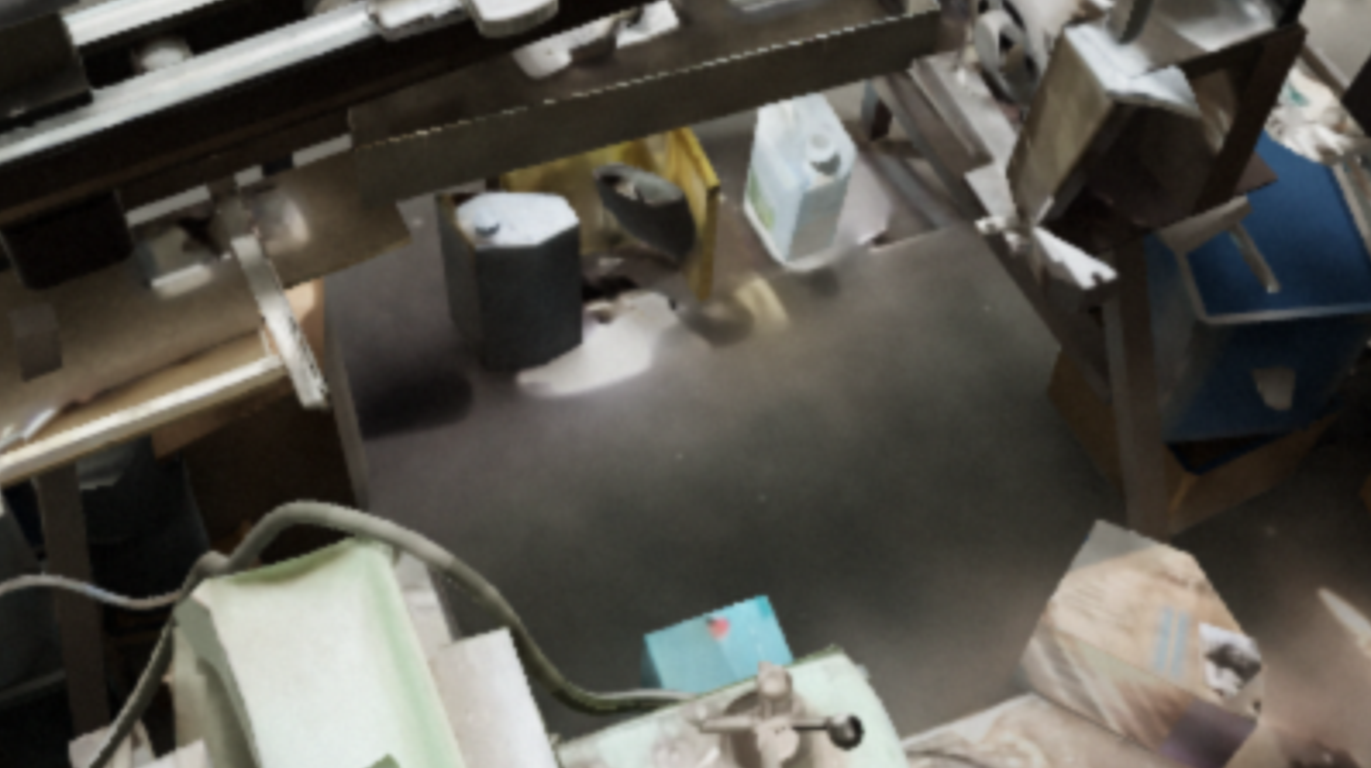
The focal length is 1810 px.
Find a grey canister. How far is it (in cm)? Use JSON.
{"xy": [528, 322], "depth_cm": 270.1}
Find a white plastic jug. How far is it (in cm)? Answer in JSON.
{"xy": [790, 222], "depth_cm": 280.6}
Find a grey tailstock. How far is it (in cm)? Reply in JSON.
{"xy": [8, 77], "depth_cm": 166.9}
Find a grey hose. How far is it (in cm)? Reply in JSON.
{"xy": [525, 649], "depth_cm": 153.4}
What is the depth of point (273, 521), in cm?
152.4
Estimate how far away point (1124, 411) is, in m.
2.33
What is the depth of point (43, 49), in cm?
166.1
